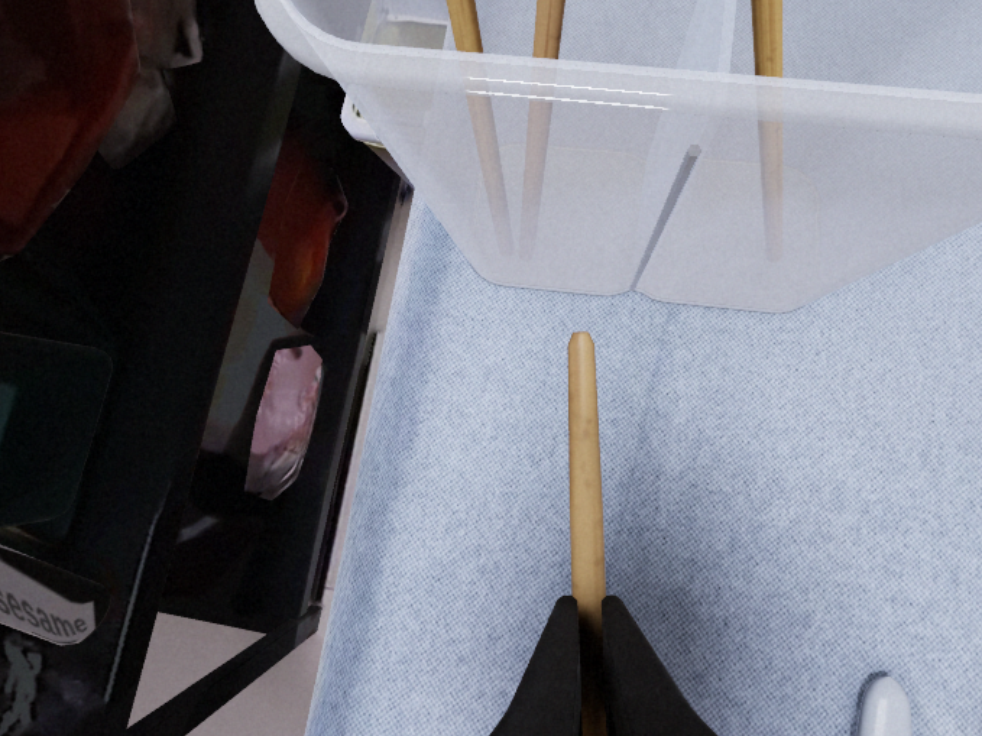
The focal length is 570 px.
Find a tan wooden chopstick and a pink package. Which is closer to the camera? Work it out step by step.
Tan wooden chopstick: at (547, 35), depth ~ 13.5 cm
Pink package: at (298, 411), depth ~ 93.5 cm
Comparison: 13.5 < 93.5
Answer: tan wooden chopstick
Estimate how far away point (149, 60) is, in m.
0.574
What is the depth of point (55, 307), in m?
0.617
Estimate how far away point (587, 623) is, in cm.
9.5
